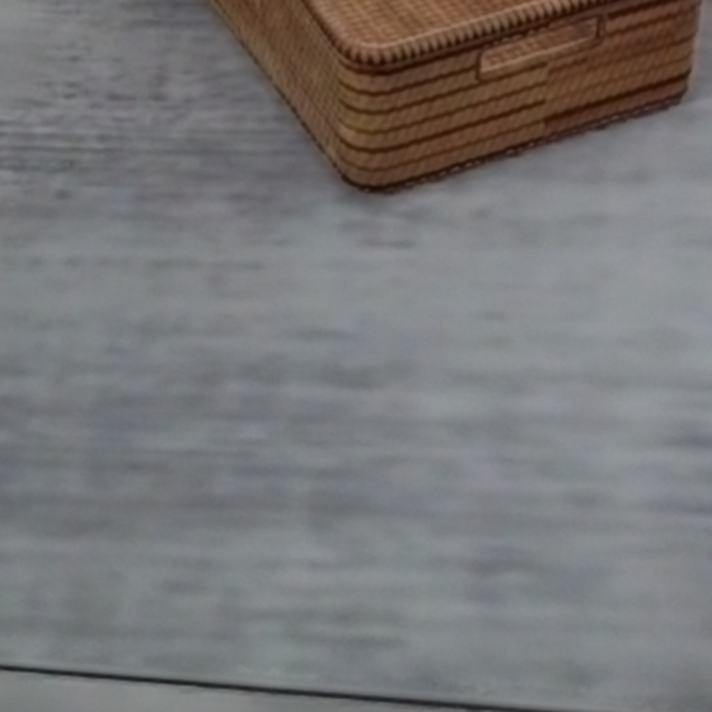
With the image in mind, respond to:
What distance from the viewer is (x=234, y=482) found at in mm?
2017

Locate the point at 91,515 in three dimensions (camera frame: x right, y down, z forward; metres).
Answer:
(-0.170, 0.103, 1.995)

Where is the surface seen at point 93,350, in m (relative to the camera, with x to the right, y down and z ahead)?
(-0.179, -0.004, 2.113)

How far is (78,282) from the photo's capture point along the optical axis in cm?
216.5

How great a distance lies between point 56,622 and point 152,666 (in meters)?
0.072

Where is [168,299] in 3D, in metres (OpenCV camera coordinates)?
(-0.130, -0.039, 2.151)

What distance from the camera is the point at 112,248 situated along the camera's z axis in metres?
2.193

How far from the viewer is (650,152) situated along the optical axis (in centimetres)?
226.5

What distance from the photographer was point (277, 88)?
2.311 m

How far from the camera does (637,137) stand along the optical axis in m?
2.278

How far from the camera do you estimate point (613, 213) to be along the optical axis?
7.265 feet

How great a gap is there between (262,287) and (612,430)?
275 mm

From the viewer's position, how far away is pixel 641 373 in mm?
2090

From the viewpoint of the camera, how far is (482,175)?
7.374ft
